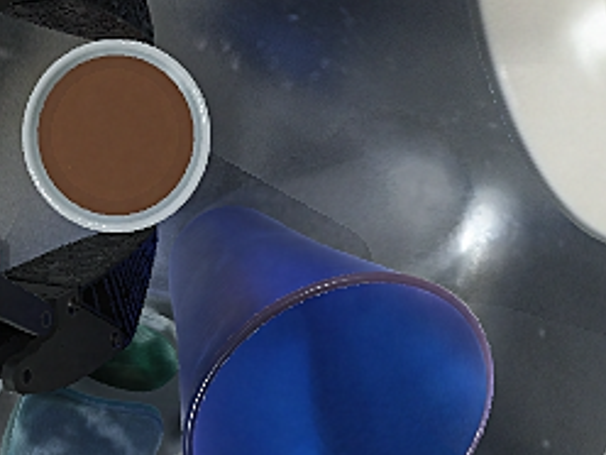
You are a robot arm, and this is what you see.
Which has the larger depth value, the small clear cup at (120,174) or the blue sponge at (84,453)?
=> blue sponge
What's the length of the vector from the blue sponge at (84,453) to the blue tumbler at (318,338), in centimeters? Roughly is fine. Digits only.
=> 12
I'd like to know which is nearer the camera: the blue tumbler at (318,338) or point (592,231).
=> point (592,231)
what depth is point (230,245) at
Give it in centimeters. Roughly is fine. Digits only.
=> 18
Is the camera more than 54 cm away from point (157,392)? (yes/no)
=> No
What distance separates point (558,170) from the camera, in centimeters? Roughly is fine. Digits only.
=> 16
